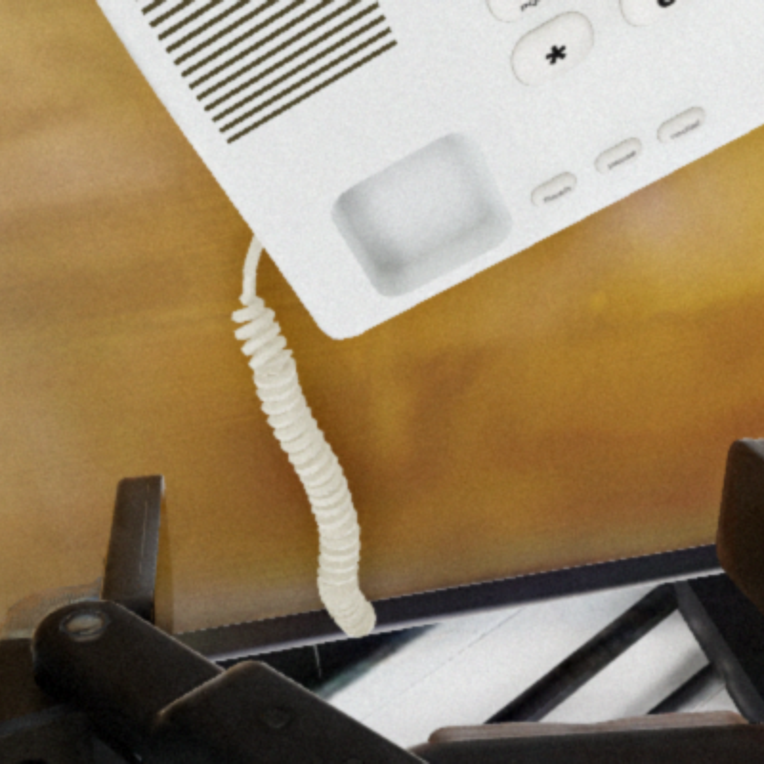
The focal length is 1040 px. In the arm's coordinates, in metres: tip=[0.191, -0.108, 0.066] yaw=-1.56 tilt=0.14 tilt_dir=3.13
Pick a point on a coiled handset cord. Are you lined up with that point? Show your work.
Coiled handset cord: at (339, 596)
Spot straight below the gripper: (340, 234)
Error right in the image ≈ 0.001 m
Error up in the image ≈ -0.131 m
Image right, in the arm's axes = (cos(yaw), sin(yaw)) = (cos(-1.56), sin(-1.56)) = (0.011, -1.000)
Image up, in the arm's axes = (-sin(yaw), cos(yaw)) = (1.000, 0.011)
Move = error right × image right + error up × image up = 0.001 × (0.011, -1.000) + (-0.131) × (1.000, 0.011) = (-0.131, -0.002) m
Goal = tip + move = (0.191, -0.108) + (-0.131, -0.002) = (0.060, -0.110) m
Distance to move = √((-0.131)² + (-0.002)²) = 0.131 m
Lined up (within 0.02 m)? 0.131 ≥ 0.02, so no
